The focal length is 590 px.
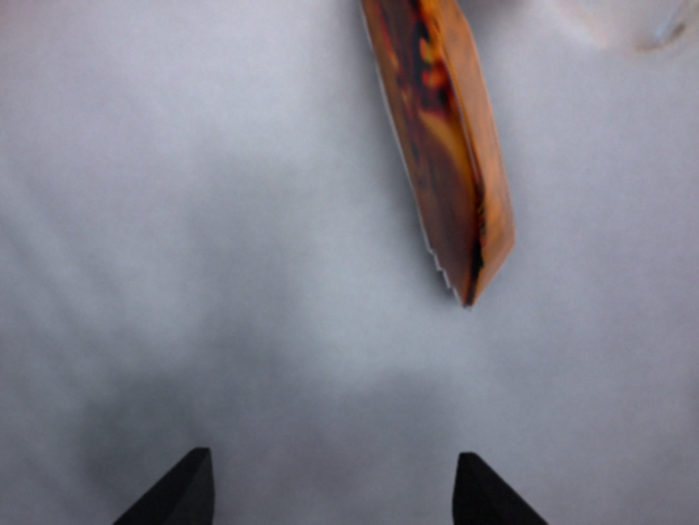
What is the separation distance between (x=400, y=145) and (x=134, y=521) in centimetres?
10.0

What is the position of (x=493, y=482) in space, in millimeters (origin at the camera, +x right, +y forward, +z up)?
(23, 93, -35)

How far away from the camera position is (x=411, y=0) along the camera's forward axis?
0.368ft

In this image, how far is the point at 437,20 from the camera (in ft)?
0.365

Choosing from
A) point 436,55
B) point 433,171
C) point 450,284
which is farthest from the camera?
point 450,284

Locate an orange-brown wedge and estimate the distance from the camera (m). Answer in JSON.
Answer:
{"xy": [439, 168], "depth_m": 0.129}

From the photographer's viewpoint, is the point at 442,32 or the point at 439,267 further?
the point at 439,267

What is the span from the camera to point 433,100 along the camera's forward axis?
0.391 ft

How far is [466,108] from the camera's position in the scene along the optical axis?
11.7cm

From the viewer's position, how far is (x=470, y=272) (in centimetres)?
14.1

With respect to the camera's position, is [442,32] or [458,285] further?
[458,285]

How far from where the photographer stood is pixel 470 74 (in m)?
0.124

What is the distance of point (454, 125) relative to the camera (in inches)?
4.56

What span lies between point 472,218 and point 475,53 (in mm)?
38

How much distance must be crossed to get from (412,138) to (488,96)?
0.070ft

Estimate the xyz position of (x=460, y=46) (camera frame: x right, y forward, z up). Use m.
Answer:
(0.023, 0.122, 0.045)

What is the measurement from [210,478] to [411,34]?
3.64 inches

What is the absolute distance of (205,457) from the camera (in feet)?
0.329
